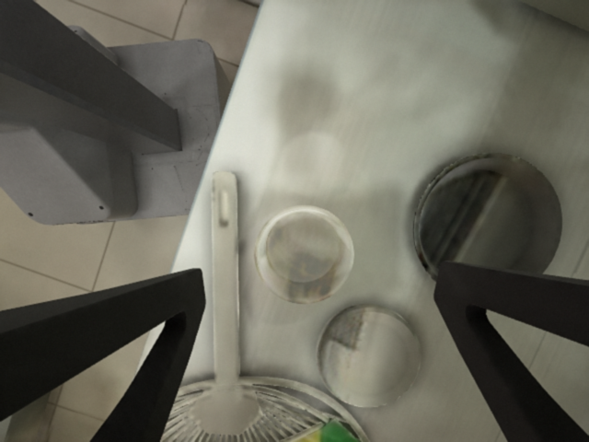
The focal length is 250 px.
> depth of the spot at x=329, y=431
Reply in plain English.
The spot at x=329, y=431 appears at a camera distance of 7 inches.
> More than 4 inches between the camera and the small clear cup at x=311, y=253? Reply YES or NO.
YES
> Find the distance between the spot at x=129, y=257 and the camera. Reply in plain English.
The distance from the camera to the spot at x=129, y=257 is 40 inches.
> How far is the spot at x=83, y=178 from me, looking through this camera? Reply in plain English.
The distance between the lens and the spot at x=83, y=178 is 23 inches.
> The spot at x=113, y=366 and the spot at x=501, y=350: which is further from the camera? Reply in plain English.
In terms of distance to the camera, between the spot at x=113, y=366 and the spot at x=501, y=350 the larger belongs to the spot at x=113, y=366.
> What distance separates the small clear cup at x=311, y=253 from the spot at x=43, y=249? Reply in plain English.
The distance of the small clear cup at x=311, y=253 from the spot at x=43, y=249 is about 53 inches.
